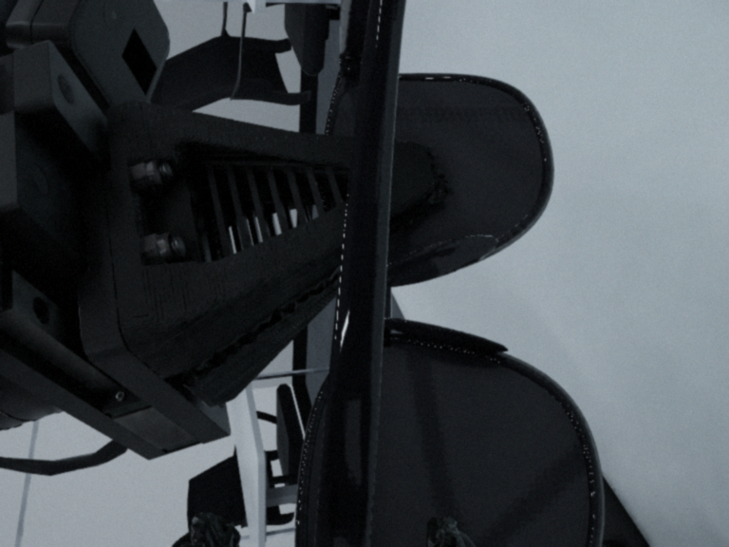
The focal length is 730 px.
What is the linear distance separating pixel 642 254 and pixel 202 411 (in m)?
0.25

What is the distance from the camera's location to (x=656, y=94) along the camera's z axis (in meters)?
0.34

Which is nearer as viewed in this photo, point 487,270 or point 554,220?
point 554,220

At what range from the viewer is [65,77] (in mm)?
163

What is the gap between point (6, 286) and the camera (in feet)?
0.46

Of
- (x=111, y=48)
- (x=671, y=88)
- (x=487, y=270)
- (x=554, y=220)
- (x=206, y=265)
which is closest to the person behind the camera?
(x=206, y=265)

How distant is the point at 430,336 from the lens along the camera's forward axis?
15.5 cm

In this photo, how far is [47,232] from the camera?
0.473ft

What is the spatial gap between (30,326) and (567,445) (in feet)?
0.35

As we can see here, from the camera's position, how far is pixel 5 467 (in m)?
0.29

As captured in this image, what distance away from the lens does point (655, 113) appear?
34.1 centimetres

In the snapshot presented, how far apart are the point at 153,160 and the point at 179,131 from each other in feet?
0.04

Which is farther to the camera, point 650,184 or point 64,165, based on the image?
point 650,184

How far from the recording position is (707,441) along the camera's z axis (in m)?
0.33

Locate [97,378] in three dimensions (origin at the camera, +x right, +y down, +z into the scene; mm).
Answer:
(-62, 24, 168)

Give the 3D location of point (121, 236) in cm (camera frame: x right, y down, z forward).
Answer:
(-5.3, -0.8, 15.8)
